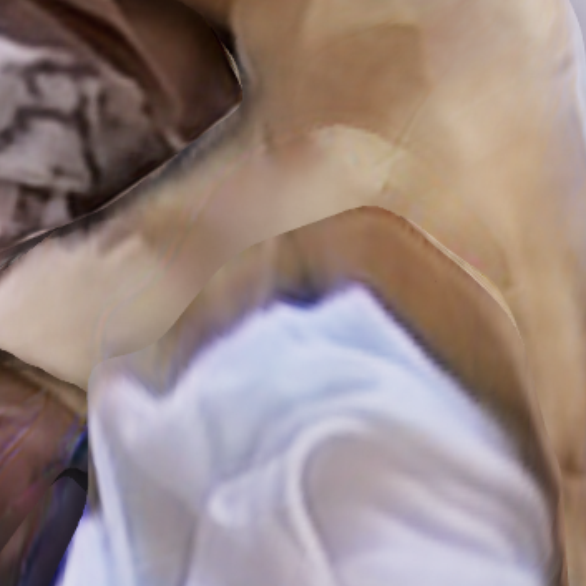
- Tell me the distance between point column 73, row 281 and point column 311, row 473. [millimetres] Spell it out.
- Ninety millimetres
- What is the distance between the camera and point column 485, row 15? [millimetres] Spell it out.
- One hundred forty-eight millimetres
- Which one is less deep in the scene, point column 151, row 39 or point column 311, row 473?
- Point column 311, row 473
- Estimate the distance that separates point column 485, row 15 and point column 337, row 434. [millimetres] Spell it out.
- One hundred eight millimetres
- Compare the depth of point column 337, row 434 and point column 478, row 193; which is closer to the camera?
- Point column 337, row 434
